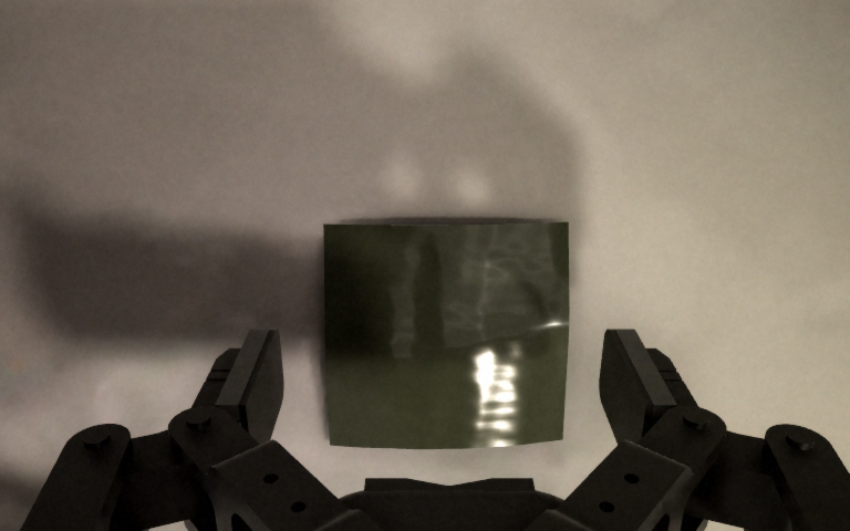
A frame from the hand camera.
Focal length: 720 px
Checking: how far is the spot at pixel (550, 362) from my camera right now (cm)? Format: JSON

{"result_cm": 21.3}

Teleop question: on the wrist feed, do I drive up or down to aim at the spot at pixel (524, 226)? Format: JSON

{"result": "up"}

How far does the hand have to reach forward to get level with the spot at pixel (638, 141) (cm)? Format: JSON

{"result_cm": 3.4}

